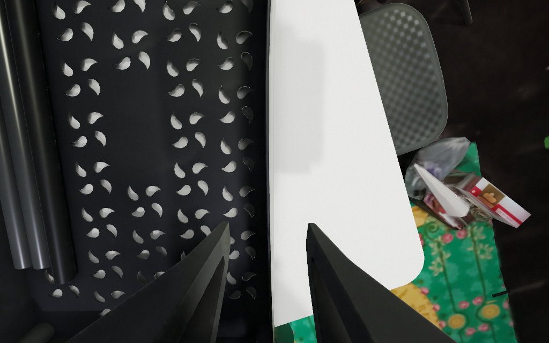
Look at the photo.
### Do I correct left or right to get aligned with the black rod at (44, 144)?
Left

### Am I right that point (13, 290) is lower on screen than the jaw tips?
Yes

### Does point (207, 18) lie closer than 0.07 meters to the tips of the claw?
No

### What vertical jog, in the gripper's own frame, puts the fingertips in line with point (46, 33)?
0.081 meters up

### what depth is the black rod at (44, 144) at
0.152 meters

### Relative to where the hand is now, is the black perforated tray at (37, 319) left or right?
Left

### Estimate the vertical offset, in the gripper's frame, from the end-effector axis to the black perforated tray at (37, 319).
0.115 meters down

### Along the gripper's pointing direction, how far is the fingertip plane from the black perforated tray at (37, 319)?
0.023 meters

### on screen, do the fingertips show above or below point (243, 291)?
Above

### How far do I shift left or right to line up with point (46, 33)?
0.141 meters left

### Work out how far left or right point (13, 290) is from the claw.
0.186 meters left

